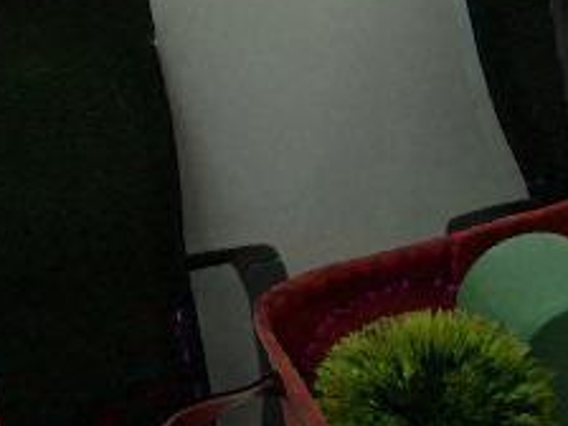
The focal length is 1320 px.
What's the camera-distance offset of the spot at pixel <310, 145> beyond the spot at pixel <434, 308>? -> 72 cm.
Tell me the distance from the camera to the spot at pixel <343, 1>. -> 138 cm.
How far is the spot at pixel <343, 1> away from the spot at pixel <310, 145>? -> 16 cm.
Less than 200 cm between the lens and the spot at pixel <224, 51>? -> Yes.
